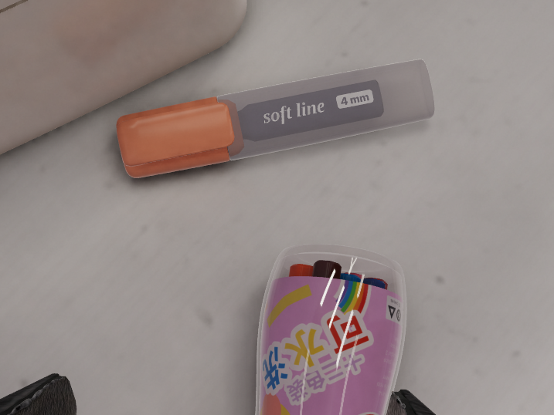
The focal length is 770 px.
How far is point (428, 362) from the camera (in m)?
0.287
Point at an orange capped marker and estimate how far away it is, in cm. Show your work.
Location: (378, 86)
Edges: (321, 76), (333, 139)
Size in pixels = sqrt((333 - 321)^2 + (139 - 76)^2) = 64 px
True size ≈ 2.4 cm
Distance from the camera = focal length * true size / size in pixels = 770 * 2.4 / 64 = 28.9 cm
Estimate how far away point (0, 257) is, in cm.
29.5
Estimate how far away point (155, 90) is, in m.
0.312
